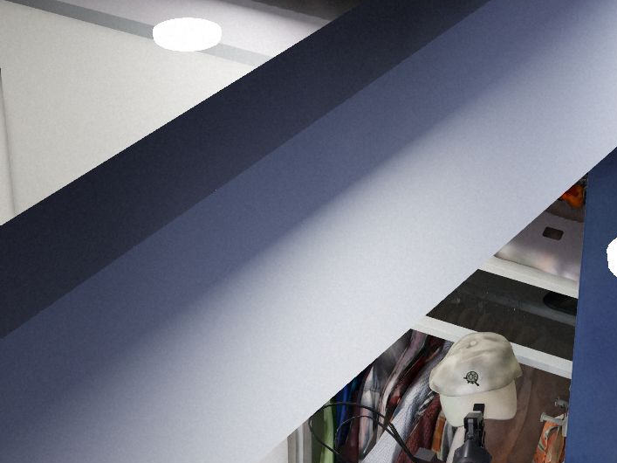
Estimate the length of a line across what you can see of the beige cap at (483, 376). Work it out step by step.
Actual span ≈ 18.9 cm
Edge pixels: (429, 385), (522, 371)
Span in pixels = √((522 - 429)² + (385 - 371)²) = 94 px
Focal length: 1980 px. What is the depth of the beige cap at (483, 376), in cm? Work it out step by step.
Distance = focal length × actual span / span in pixels = 1980 × 18.9 / 94 = 398.1 cm
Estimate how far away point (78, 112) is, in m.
4.193
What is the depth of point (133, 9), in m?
3.885
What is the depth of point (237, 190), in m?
2.241
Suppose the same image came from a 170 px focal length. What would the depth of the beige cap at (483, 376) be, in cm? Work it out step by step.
Distance = focal length × actual span / span in pixels = 170 × 18.9 / 94 = 34.2 cm
